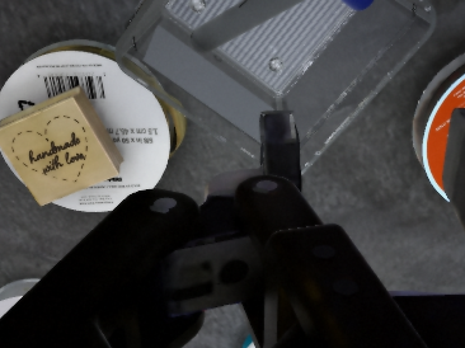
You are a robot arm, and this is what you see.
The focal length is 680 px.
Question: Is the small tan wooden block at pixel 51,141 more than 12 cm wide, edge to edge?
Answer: no

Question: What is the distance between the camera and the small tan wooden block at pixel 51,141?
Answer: I'd say 37 cm.

